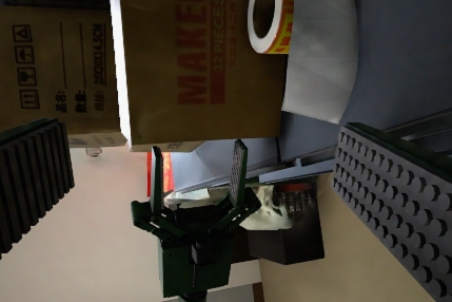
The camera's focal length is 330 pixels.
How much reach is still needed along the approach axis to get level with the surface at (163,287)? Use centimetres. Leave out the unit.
22.9

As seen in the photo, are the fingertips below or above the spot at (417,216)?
above

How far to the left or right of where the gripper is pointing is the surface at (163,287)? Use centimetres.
5.7 to the left

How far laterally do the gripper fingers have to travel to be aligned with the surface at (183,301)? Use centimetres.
3.4 to the left

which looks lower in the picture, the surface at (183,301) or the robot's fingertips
the surface at (183,301)

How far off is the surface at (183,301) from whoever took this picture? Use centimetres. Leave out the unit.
46.5

